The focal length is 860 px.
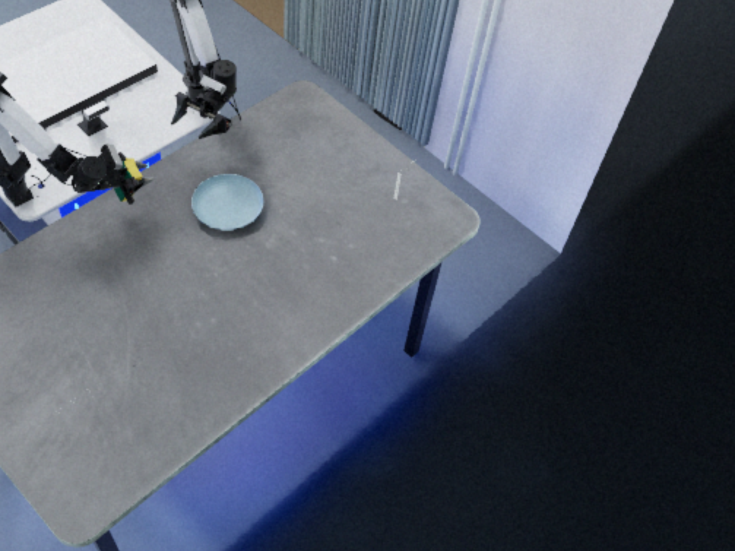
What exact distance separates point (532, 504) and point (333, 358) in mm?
824

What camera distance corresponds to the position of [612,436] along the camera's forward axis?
9.567 feet

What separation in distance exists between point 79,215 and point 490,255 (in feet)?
5.239

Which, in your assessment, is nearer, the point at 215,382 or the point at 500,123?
the point at 215,382

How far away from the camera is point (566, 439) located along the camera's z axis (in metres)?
2.896

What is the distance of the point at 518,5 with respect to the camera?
110.47 inches

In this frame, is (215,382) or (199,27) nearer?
(215,382)

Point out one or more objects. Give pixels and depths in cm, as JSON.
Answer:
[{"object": "blue plate", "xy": [237, 199], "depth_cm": 240.4}]

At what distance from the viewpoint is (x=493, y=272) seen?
327.2cm

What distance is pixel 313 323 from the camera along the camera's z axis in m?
2.196

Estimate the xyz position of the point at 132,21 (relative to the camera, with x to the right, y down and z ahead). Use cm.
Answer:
(-106.8, -115.5, 391.8)

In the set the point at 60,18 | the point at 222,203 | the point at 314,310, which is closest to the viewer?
the point at 314,310

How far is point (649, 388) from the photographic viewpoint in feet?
9.963

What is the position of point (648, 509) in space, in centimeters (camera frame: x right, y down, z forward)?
(91.0, 75.8, 277.6)

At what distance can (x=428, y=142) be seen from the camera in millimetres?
3575

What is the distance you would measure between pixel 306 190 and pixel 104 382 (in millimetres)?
776

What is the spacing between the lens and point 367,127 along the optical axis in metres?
2.611

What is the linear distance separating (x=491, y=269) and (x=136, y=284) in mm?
1505
